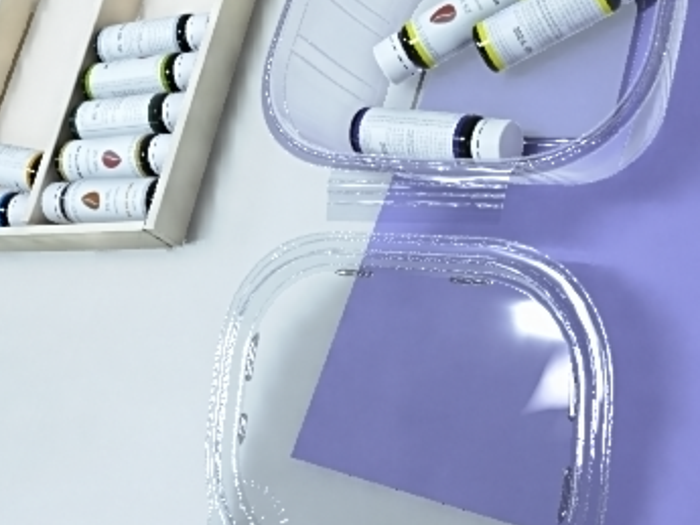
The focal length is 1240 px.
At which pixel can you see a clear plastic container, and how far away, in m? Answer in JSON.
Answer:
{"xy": [396, 380], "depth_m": 0.488}

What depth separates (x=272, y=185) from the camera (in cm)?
60.2

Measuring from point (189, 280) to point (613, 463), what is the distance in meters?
0.24

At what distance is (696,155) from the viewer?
0.49 metres

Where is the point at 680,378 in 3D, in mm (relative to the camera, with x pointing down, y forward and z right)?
(42, 454, 121)

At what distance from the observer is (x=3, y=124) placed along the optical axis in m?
0.73

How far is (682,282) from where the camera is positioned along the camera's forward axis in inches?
18.43

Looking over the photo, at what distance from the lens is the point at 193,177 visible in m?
0.62

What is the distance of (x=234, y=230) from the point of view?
0.60 meters

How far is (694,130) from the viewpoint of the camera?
0.49m

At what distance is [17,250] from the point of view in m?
0.67

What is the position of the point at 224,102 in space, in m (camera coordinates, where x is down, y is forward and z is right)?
(-0.083, 0.642, -0.065)
